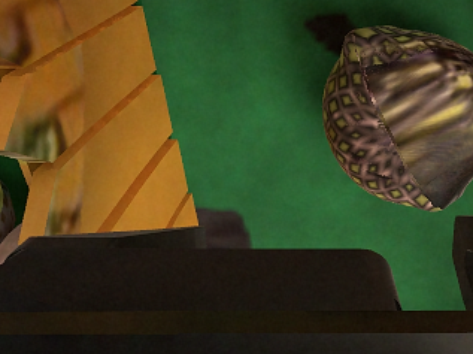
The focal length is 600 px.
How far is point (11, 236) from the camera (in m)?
0.30
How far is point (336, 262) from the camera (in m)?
0.10
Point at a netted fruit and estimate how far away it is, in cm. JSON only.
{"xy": [421, 93], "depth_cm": 22.1}
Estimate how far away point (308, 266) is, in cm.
10.3
